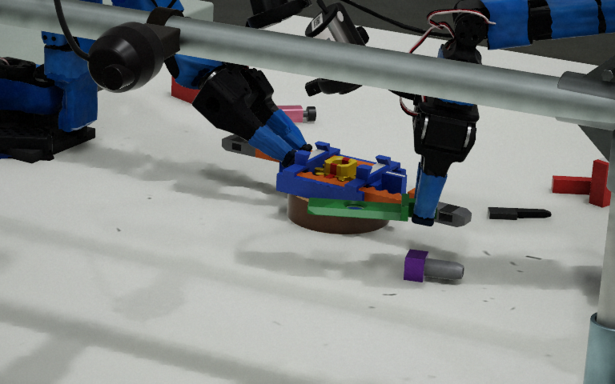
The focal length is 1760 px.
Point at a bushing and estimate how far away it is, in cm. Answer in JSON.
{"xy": [419, 258], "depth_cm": 143.2}
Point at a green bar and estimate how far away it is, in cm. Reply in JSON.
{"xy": [372, 210], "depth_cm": 141.5}
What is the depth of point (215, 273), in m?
1.437
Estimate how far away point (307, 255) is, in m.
1.483
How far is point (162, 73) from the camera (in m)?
1.980
